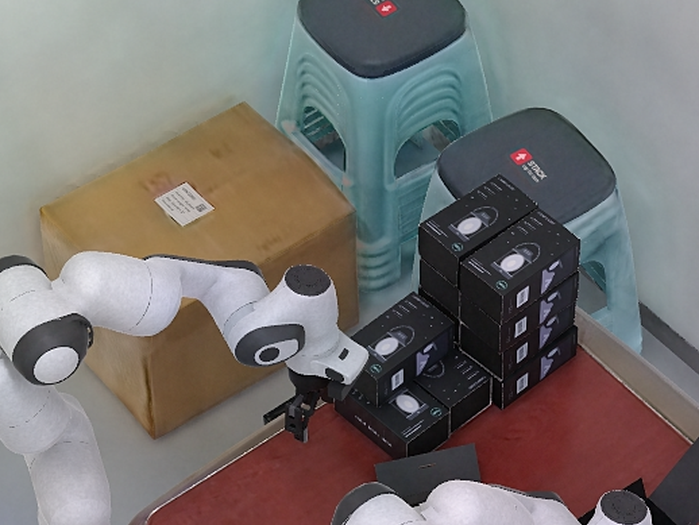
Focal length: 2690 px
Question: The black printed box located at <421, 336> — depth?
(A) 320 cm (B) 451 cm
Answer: (B)

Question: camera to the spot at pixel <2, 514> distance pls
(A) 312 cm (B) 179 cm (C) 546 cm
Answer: (C)

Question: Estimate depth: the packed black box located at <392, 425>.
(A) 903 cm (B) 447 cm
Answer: (B)

